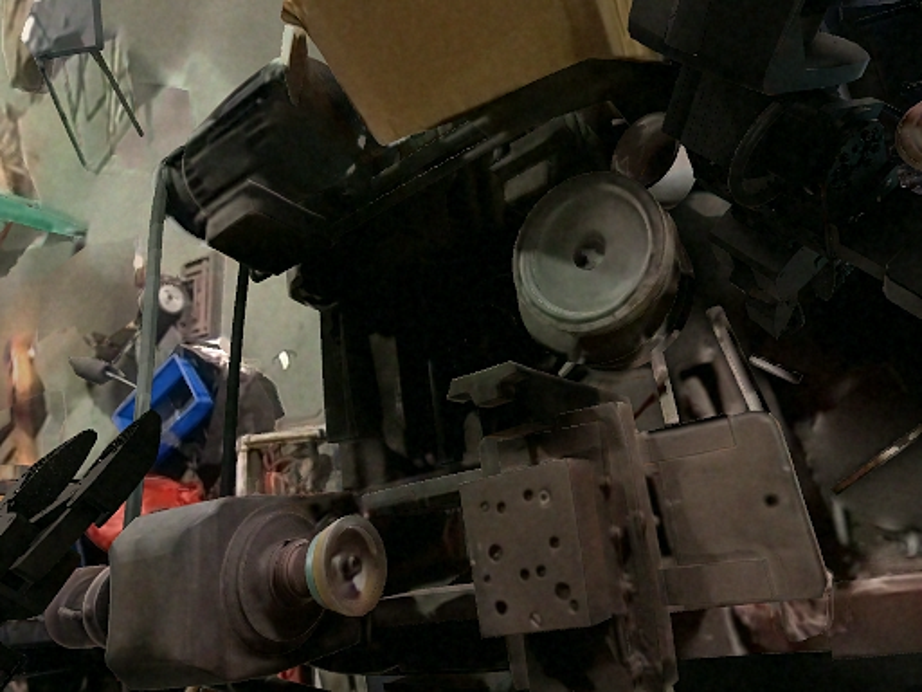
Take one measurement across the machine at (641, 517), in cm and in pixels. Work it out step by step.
Physical size ≈ 23.9 cm
Edge pixels: (468, 544), (801, 494)
Size in the image = √((801 − 468)² + (544 − 494)²) = 337 px
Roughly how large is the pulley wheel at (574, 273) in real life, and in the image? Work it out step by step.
Physical size ≈ 15.9 cm
Edge pixels: (533, 315), (651, 196)
Size in the image = √((651 − 533)² + (315 − 196)²) = 168 px
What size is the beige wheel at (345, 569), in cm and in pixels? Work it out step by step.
Physical size ≈ 7.6 cm
Edge pixels: (345, 515), (345, 615)
Size in the image = 615 − 515 = 100 px
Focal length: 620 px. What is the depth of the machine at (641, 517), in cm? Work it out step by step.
Depth = focal length × physical size / size in the image = 620 × 23.9 / 337 = 44.0 cm
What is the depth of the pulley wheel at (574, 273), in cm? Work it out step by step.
Depth = focal length × physical size / size in the image = 620 × 15.9 / 168 = 58.7 cm
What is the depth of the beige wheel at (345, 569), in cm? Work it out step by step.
Depth = focal length × physical size / size in the image = 620 × 7.6 / 100 = 47.1 cm
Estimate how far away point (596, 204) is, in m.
0.625
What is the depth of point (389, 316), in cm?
90.7
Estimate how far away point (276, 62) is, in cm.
67.6
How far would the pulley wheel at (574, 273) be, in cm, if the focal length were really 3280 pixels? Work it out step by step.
Depth = focal length × physical size / size in the image = 3280 × 15.9 / 168 = 310.4 cm
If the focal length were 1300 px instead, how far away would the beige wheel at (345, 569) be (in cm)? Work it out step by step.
Depth = focal length × physical size / size in the image = 1300 × 7.6 / 100 = 98.8 cm
